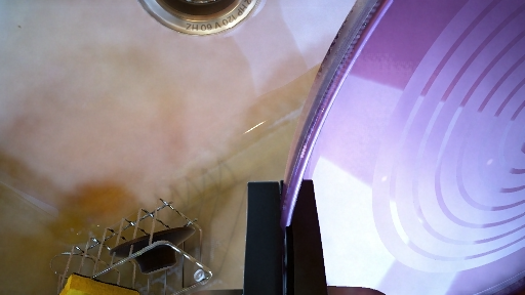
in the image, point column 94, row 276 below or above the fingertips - below
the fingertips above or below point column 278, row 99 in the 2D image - below
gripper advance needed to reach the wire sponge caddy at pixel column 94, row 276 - 22.1 centimeters
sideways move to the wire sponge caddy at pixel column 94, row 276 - left by 15.3 centimeters
